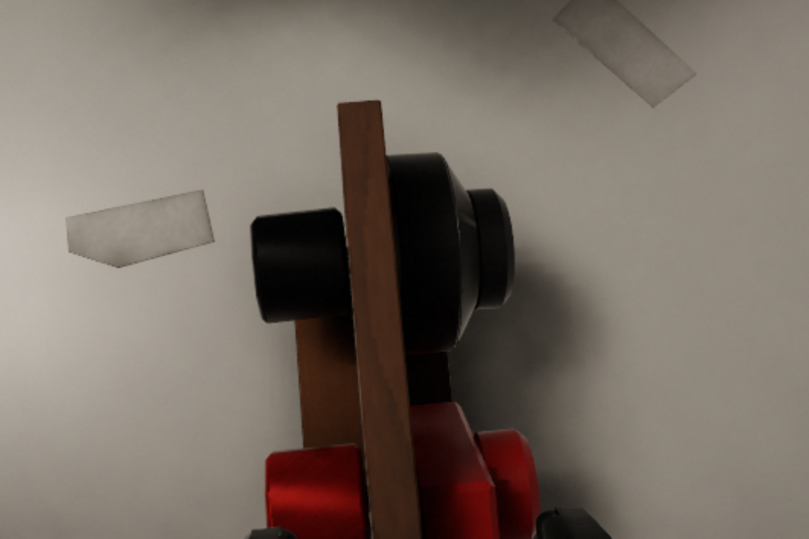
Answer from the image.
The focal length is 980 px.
[request] does the black plug located at (302,250) fall within 0.04 metres of gripper tips
[reply] No.
[request] Ignoring left-right and up-down, how far ahead of the fingers along the gripper's axis is the spot at (712,344)?
[reply] 0.081 metres.
[request] Is the gripper more to the left than the spot at (808,78) is?
[reply] Yes.
[request] From the wrist camera, does the spot at (712,344) show up left or right of the gripper?
[reply] Right.
[request] Please tell me if, in the camera image, the end effector must shift up or down to be aimed at the spot at (808,78).
[reply] Up.
[request] Tool tip moves 0.2 metres along its heading. Still short of the spot at (808,78) afterwards?
[reply] No.
